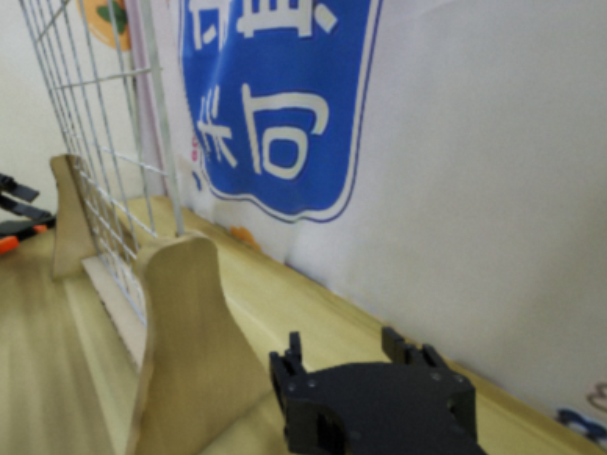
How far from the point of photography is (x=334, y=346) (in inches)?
11.82

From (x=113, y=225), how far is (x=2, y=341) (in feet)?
0.63

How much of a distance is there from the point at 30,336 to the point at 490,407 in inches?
20.01

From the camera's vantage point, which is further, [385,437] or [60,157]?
[60,157]

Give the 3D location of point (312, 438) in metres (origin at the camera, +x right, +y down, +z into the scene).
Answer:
(0.002, 0.091, 0.106)

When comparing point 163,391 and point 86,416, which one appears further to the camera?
point 86,416

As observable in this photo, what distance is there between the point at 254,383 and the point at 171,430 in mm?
73

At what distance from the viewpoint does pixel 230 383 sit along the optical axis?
0.629 ft

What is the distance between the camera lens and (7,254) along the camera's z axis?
399mm

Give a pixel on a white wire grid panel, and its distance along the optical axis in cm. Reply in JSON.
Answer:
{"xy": [166, 147], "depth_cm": 11.0}

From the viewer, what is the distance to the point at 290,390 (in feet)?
0.37

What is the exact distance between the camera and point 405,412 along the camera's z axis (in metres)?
0.10

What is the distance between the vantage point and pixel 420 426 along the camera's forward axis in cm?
9.4

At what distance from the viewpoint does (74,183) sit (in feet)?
1.10

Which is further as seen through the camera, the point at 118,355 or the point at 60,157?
the point at 60,157

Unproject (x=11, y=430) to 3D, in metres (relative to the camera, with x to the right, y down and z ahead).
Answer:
(-0.248, 0.172, 0.185)

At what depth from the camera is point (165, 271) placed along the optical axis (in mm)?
121
